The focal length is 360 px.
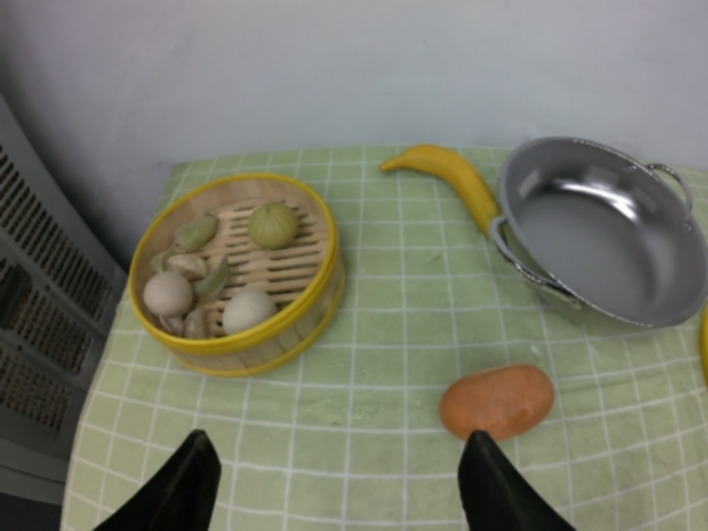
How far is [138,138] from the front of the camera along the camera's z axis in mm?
503

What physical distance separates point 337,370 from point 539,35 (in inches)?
18.69

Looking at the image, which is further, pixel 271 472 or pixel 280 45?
pixel 280 45

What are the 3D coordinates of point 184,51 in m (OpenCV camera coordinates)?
(-0.233, -0.294, 0.391)

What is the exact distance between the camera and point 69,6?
0.971 feet

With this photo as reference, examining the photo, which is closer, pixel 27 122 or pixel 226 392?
pixel 226 392

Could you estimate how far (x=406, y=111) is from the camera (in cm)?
47.4

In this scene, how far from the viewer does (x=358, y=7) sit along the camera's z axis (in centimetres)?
35.4

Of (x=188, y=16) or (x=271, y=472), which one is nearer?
(x=271, y=472)

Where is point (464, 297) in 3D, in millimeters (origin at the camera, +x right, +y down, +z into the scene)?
(110, 32, 346)

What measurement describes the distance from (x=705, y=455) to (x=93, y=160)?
99.6 centimetres

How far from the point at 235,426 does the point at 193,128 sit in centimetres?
44.2

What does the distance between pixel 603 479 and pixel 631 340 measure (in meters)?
0.152

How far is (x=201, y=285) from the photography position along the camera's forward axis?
328 millimetres

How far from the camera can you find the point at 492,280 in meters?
0.354

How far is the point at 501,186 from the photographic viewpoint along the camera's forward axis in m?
0.338

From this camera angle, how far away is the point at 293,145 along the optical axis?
0.528 m
